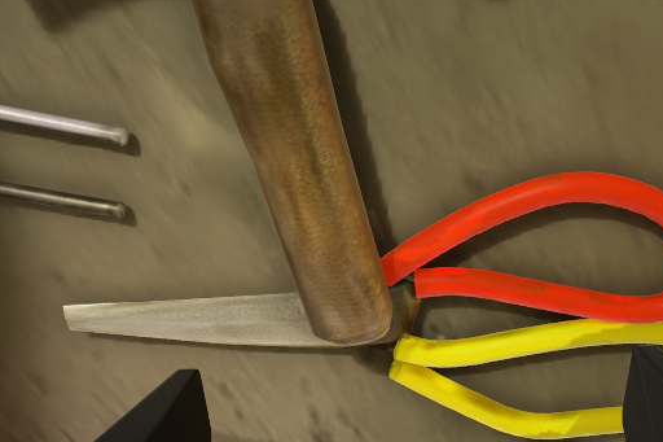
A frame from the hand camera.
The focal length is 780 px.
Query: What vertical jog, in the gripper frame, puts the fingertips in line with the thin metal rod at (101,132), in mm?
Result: down by 13 mm
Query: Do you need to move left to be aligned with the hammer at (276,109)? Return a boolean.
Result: true
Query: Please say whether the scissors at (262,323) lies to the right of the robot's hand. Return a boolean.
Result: false
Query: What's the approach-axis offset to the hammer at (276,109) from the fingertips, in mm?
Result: about 92 mm
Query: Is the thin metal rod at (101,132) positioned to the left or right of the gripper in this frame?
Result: left
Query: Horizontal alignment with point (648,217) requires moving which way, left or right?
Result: right
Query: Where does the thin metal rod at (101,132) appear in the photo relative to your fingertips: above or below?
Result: above
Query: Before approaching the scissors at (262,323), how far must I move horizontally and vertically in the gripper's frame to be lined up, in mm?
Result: left by 43 mm / down by 80 mm
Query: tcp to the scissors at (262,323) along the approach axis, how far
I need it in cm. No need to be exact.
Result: about 11 cm
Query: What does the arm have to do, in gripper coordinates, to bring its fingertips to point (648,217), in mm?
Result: right by 73 mm / down by 41 mm / forward by 114 mm
